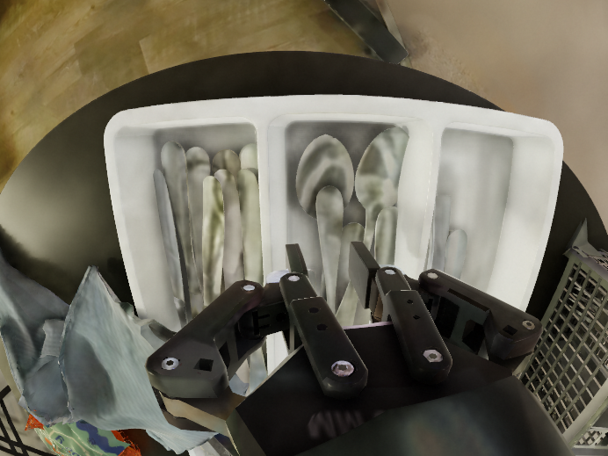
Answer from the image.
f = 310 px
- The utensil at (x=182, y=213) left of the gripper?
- yes
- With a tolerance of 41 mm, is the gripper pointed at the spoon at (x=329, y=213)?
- yes
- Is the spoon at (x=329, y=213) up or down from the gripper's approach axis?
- up
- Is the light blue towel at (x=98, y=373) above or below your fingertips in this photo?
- below
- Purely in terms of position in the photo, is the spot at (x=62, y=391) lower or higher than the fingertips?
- lower
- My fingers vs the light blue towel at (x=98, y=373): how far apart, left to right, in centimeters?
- left: 18.9 cm
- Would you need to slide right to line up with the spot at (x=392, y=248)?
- yes
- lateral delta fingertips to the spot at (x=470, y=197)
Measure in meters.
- right: 0.114 m
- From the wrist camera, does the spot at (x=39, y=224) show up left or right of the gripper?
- left
